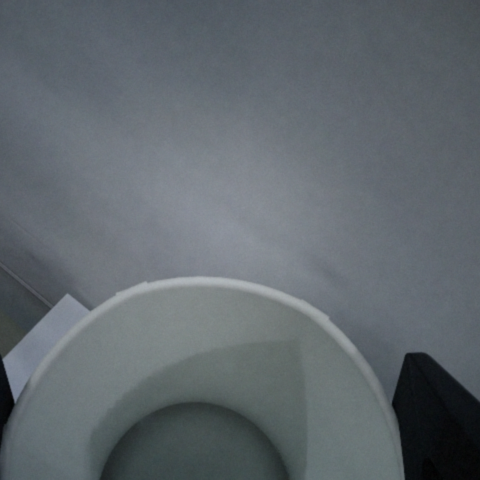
**Question:** Tell me the gap between the fingertips and point (x=180, y=436). Roughly is fine.
**Answer:** Estimated at 0.09 m.

**Question:** In this picture, how far from the camera is point (x=193, y=319)? Roughly is fine.
**Answer:** Somewhere near 0.12 m.

